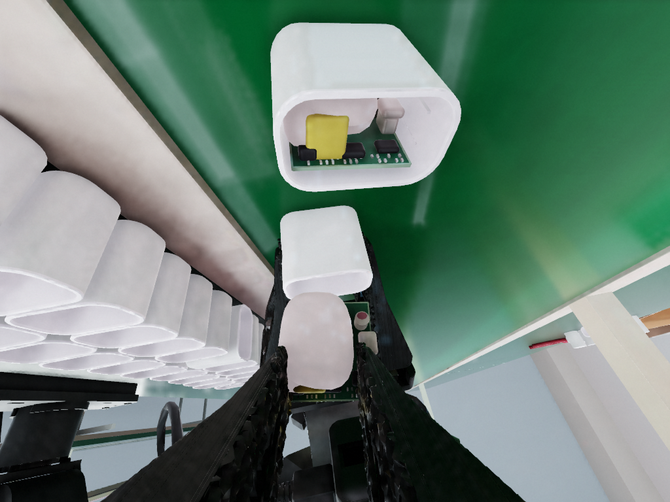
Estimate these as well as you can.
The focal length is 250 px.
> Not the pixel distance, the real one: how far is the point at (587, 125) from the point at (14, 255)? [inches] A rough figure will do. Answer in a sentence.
The distance separating the point at (587, 125) and the point at (14, 255) is roughly 9 in.
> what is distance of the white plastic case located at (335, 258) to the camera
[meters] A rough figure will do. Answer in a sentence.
The estimated depth of the white plastic case located at (335, 258) from the camera is 0.12 m.
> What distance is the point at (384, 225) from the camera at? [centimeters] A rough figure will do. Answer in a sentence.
The distance from the camera to the point at (384, 225) is 16 cm.
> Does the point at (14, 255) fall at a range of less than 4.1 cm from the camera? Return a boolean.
false
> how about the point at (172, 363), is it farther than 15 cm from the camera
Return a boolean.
true
